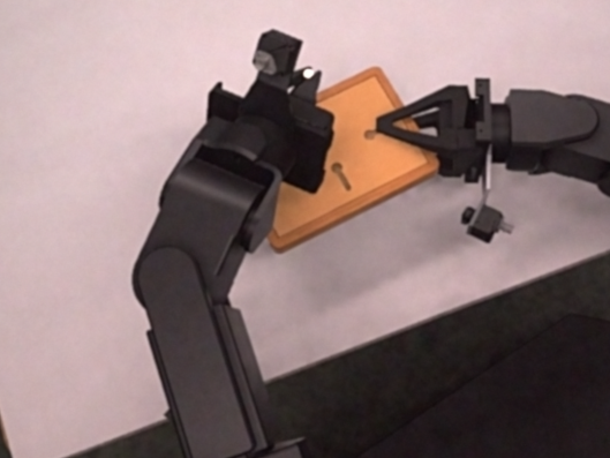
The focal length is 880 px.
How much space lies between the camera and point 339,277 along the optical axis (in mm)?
874

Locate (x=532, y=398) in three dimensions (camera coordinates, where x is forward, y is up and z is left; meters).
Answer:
(1.315, -0.256, -0.343)

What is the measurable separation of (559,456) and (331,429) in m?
0.417

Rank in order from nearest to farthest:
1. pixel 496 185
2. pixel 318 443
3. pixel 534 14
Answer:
pixel 496 185 → pixel 534 14 → pixel 318 443

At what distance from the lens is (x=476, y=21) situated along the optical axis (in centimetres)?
96.0

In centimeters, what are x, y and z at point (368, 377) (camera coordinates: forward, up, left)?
(156.9, -26.5, -11.3)

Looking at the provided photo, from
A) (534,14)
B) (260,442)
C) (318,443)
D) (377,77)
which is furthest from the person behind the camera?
(318,443)

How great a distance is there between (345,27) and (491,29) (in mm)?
162

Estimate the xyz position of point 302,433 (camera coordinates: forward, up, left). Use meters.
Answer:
(1.543, -0.356, 0.004)

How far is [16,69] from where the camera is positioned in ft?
3.130

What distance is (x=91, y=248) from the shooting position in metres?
0.890

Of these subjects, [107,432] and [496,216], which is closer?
[496,216]

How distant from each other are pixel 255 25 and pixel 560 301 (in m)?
0.901

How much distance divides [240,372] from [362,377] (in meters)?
0.999

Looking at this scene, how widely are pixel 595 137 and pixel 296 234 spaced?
283 millimetres

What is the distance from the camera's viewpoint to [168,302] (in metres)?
0.598

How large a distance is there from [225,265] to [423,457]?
77.8 cm

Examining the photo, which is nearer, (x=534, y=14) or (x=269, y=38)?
(x=269, y=38)

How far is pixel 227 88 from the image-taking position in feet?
3.089

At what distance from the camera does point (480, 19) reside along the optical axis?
3.153ft

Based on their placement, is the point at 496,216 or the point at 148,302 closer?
the point at 148,302

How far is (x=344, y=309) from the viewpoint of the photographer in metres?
0.864

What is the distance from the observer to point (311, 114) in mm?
677
